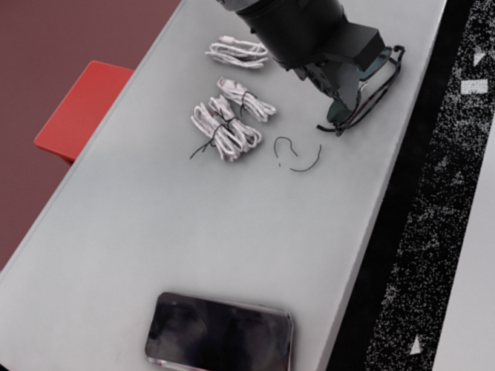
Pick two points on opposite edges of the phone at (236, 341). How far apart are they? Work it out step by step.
Actual size ~ 14.5 cm
Edge pixels: (151, 320), (290, 355)
Size in the image = sqrt((290 - 151)**2 + (355 - 320)**2) = 143 px
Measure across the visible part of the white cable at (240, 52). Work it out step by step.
Actual size ~ 7.7 cm
Edge pixels: (209, 46), (260, 56)
Size in the image = sqrt((260 - 209)**2 + (56 - 46)**2) = 52 px
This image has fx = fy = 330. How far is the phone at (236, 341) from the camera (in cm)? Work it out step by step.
Depth = focal length * actual size / size in the image = 330 * 14.5 / 143 = 33.5 cm
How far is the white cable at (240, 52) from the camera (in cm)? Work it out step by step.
Depth = focal length * actual size / size in the image = 330 * 7.7 / 52 = 48.9 cm
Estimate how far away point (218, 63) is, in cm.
48.3
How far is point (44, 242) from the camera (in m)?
0.421
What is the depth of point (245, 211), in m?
0.384
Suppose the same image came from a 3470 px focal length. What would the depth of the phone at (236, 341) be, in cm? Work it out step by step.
Depth = focal length * actual size / size in the image = 3470 * 14.5 / 143 = 351.9 cm
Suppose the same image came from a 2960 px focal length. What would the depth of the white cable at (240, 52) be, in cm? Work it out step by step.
Depth = focal length * actual size / size in the image = 2960 * 7.7 / 52 = 438.3 cm
